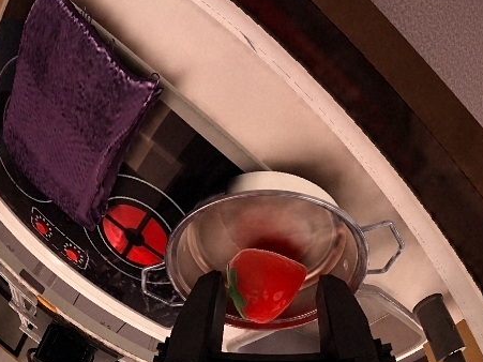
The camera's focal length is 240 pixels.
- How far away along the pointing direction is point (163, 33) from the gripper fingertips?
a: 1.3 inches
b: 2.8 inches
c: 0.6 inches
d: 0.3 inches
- a
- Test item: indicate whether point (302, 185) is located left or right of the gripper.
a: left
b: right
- b
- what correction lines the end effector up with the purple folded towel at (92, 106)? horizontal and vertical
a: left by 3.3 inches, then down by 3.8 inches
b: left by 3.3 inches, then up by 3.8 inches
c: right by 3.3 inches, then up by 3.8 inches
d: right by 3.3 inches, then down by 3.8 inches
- b
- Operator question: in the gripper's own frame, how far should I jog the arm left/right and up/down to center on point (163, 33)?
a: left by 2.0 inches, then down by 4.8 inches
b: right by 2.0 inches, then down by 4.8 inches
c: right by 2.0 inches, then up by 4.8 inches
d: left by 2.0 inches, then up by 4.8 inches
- d
